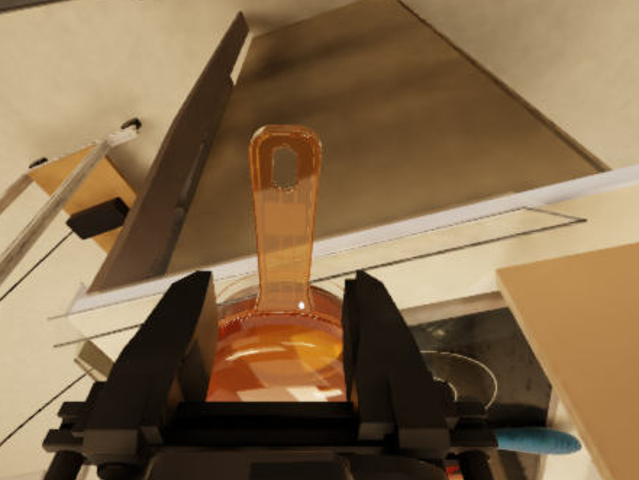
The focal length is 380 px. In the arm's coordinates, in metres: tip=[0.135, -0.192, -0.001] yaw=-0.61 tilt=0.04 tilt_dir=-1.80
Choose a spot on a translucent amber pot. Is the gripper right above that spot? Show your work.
Translucent amber pot: pixel (293, 234)
Where the gripper would land: (281, 261)
Gap right in the image ≈ 0.004 m
Gap up in the image ≈ 0.011 m
Image right, in the arm's axes = (cos(yaw), sin(yaw)) = (cos(-0.61), sin(-0.61)) = (0.820, -0.573)
Image up, in the arm's axes = (-sin(yaw), cos(yaw)) = (0.573, 0.820)
Move = gap right · image right + gap up · image up = 0.004 · (0.820, -0.573) + 0.011 · (0.573, 0.820) = (0.010, 0.007) m
Target = tip + move = (0.135, -0.192) + (0.010, 0.007) = (0.145, -0.185) m
Distance to move = √(0.010² + 0.007²) = 0.012 m
Lined up (within 0.02 m)? 0.012 < 0.02, so yes
